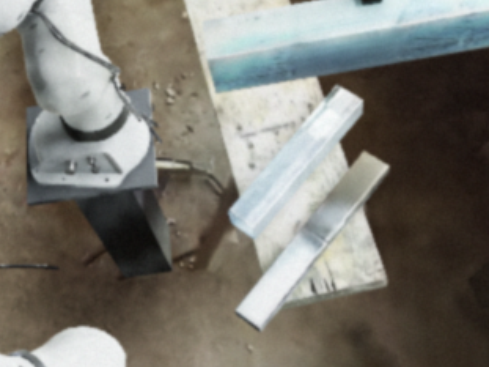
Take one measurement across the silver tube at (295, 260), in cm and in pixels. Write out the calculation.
Real size ≈ 34.8 cm
Endpoints: (246, 322), (377, 159)
Size in the image = √((377 − 246)² + (322 − 159)²) = 209 px
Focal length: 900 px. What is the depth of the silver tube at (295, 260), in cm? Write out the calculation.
Distance from the camera = focal length × real size / size in the image = 900 × 34.8 / 209 = 149.9 cm
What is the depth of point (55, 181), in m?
1.600
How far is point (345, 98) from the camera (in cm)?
151.7
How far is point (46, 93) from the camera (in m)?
1.250
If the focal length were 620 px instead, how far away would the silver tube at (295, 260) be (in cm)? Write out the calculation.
Distance from the camera = focal length × real size / size in the image = 620 × 34.8 / 209 = 103.2 cm
